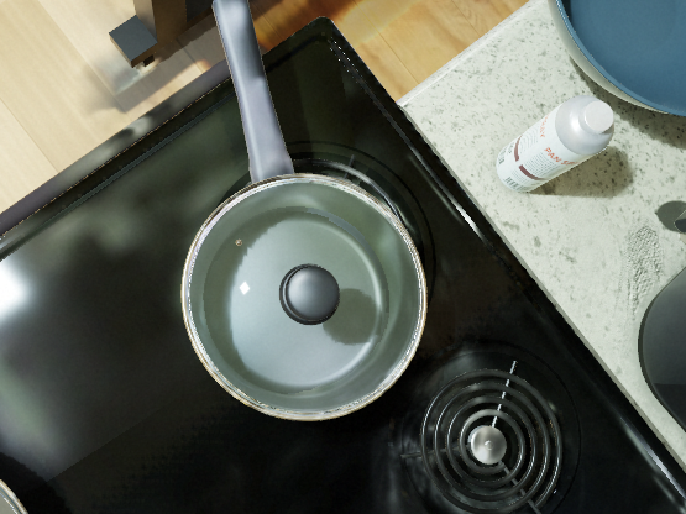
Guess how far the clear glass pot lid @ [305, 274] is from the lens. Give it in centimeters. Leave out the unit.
63.8

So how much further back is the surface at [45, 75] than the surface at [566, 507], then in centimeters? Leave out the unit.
92.4

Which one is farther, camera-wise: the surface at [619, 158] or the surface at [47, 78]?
surface at [47, 78]

